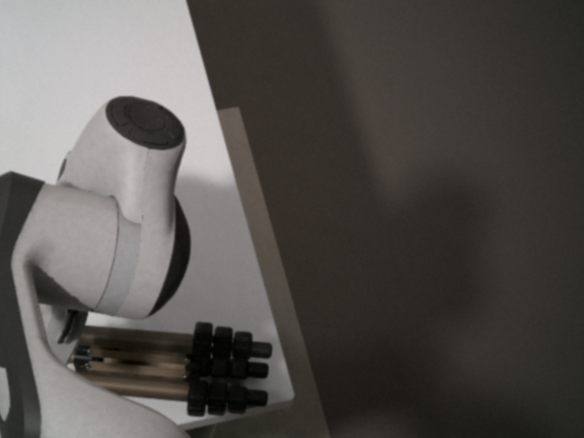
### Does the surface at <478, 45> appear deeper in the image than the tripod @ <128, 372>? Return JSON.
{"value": true}

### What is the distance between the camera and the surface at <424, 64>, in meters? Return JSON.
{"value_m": 2.43}

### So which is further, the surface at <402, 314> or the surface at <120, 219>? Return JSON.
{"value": "surface at <402, 314>"}

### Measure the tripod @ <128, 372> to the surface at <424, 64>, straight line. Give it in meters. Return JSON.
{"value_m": 1.23}

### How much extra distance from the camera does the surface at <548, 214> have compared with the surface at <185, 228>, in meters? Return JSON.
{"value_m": 1.22}

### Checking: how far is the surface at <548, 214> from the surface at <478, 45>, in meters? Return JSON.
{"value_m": 0.36}

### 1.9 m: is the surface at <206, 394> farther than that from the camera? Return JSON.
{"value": false}

